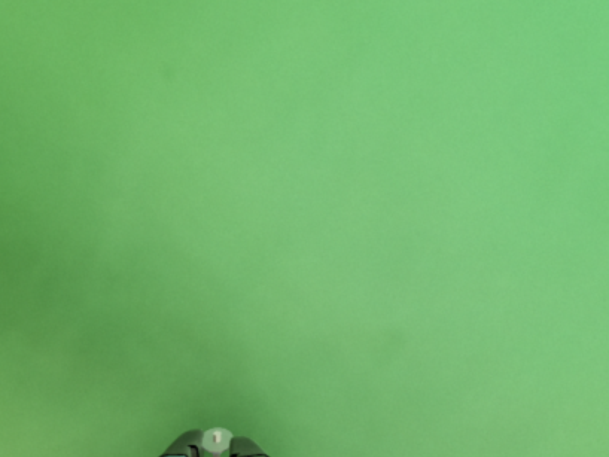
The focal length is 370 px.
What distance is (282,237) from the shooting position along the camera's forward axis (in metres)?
0.104

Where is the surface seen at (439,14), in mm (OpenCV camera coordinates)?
(30, -48, 94)

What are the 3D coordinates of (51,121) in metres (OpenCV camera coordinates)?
(-0.068, -0.028, 0.095)

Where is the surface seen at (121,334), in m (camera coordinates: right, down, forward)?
(-0.058, 0.034, 0.110)

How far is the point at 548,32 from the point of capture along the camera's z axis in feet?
0.312

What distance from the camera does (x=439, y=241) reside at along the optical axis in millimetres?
105

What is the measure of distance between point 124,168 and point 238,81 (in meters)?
0.039

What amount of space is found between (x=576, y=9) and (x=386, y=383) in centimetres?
10.4

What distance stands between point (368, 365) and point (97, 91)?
0.350 feet

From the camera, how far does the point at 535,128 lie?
9.9cm

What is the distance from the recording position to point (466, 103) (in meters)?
0.098

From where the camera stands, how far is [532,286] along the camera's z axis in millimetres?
107

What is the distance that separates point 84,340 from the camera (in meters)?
0.110

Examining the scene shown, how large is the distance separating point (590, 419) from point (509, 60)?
104mm

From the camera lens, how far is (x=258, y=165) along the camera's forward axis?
0.329ft

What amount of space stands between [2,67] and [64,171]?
1.12 inches

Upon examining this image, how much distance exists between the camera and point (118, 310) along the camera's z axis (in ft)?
0.355

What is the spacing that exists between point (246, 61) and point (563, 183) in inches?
3.33
